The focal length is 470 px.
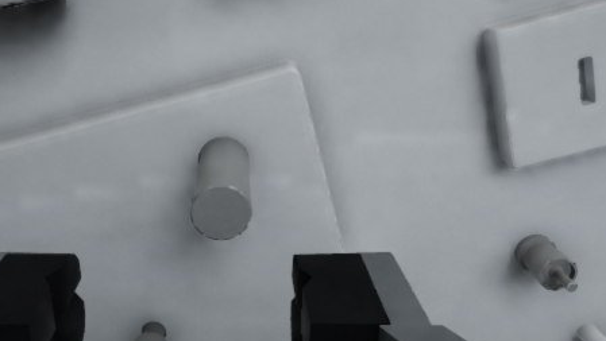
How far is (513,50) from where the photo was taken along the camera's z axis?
0.159 metres

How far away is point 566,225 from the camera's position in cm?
20.0

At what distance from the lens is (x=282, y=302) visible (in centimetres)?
18.0

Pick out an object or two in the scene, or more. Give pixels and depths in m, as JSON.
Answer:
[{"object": "grey stepped cylinder", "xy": [537, 254], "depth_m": 0.191}, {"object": "large grey peg", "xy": [215, 217], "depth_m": 0.122}]

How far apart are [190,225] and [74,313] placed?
0.091m

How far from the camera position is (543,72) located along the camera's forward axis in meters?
0.164

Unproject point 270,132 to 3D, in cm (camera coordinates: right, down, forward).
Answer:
(-1.2, -1.3, 15.3)

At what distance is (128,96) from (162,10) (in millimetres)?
32

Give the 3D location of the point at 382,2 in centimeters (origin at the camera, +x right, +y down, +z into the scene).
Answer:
(2.5, -5.7, 15.4)

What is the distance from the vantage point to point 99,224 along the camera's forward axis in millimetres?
157

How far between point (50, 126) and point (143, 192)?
1.63 inches

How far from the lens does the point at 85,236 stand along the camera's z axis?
15.8cm

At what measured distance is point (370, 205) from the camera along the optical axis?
185mm

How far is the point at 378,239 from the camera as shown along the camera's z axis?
0.627 ft
